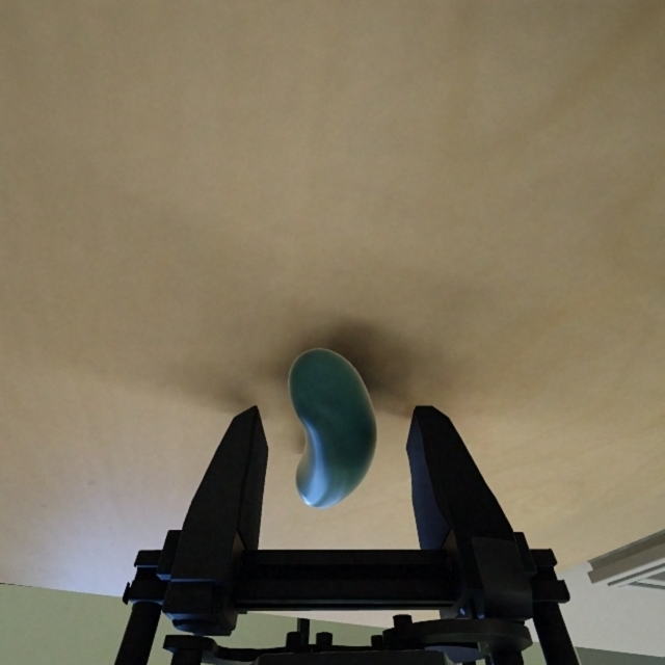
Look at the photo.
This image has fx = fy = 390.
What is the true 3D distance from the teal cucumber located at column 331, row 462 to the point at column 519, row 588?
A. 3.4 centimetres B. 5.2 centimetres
B. 5.2 centimetres
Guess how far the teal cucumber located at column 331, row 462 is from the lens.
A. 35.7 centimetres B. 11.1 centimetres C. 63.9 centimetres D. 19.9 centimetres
B. 11.1 centimetres
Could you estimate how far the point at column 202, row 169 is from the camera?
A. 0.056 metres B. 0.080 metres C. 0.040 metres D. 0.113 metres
B. 0.080 metres
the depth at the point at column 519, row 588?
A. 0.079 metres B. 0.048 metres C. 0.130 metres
A. 0.079 metres
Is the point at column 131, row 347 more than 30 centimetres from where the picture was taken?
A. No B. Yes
A. No
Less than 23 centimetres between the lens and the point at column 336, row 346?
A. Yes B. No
A. Yes
